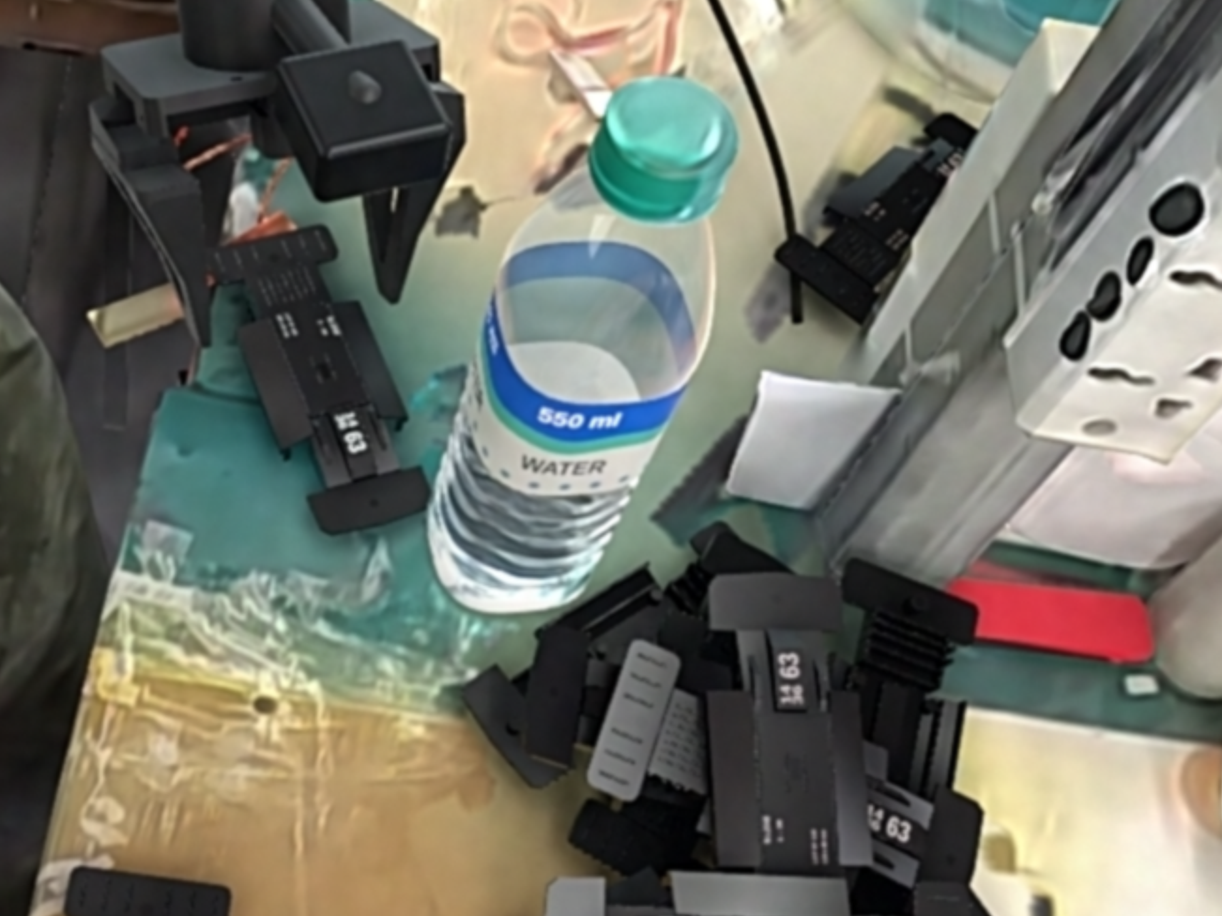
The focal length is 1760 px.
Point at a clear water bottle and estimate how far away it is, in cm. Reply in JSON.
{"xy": [626, 346], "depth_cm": 47.0}
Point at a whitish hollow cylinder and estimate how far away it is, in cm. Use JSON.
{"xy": [1219, 616], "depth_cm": 59.8}
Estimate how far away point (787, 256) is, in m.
0.692
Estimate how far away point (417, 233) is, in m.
0.621
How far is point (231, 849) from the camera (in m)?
0.558
